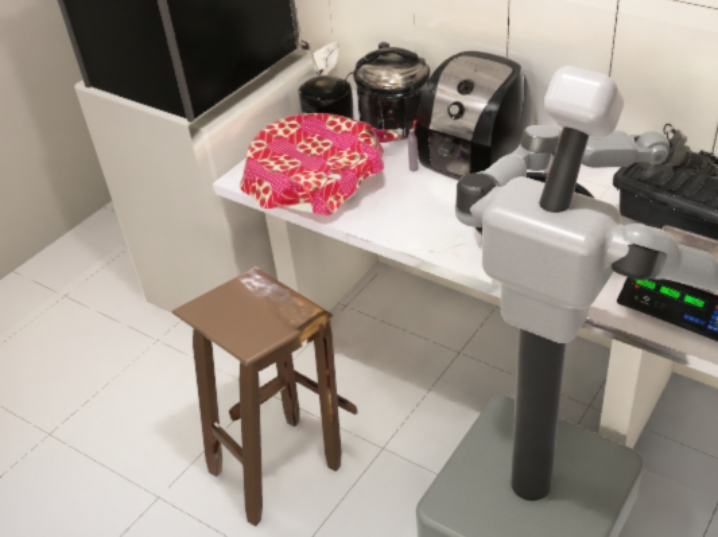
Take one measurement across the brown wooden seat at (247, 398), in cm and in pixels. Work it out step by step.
Actual span ≈ 48.3 cm
Endpoints: (199, 411), (335, 375)
Span in the image = √((335 - 199)² + (411 - 375)²) = 141 px
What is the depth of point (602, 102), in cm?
186.1
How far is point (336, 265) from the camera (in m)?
3.76
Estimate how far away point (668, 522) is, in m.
3.00
